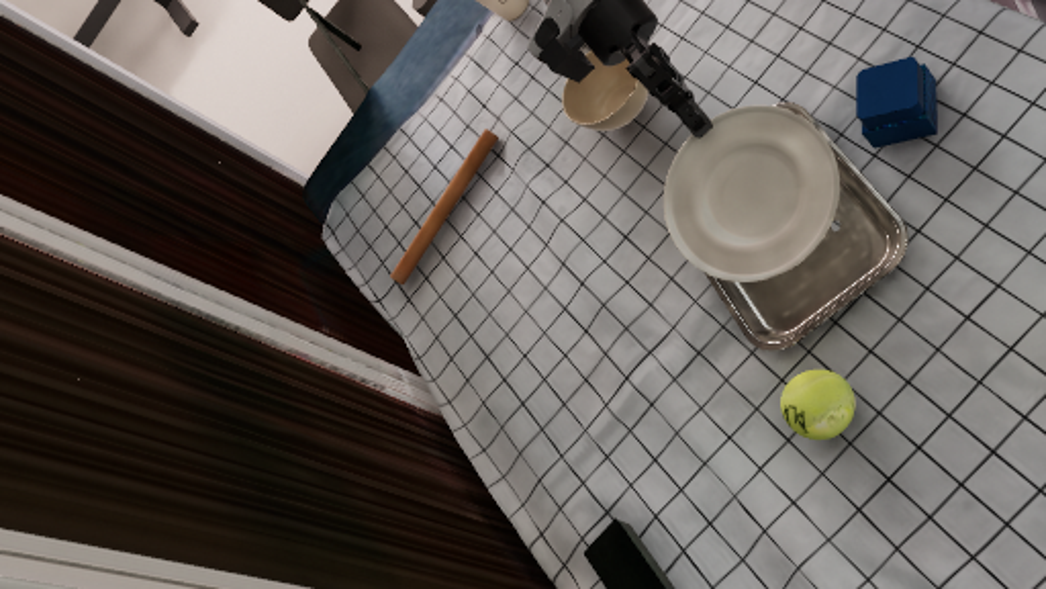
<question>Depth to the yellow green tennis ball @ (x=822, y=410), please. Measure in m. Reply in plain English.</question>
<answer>Its depth is about 0.875 m.</answer>
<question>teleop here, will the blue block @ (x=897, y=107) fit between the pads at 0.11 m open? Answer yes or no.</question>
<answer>Yes</answer>
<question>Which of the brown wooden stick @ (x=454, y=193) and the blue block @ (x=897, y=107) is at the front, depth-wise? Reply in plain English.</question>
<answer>That would be the blue block.</answer>
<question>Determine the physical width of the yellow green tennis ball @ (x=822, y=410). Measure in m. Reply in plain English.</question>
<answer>It measures about 0.066 m.</answer>
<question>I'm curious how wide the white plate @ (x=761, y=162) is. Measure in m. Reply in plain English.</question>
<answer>I'd put it at 0.182 m.</answer>
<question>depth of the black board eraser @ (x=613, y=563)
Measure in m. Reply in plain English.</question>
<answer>Depth: 0.978 m.</answer>
